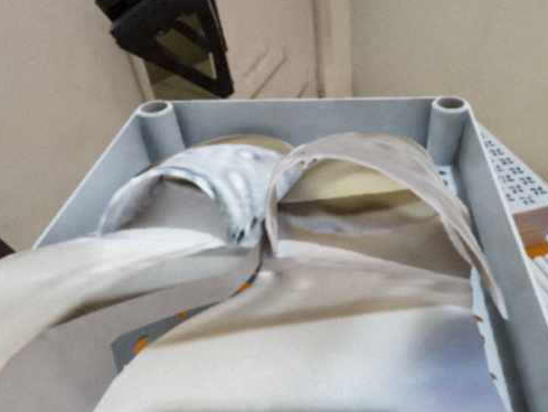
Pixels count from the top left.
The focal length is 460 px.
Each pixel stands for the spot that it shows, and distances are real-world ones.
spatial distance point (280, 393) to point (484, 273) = 106 millimetres
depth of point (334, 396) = 68 millimetres
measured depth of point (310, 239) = 194 millimetres
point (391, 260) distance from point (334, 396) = 111 millimetres
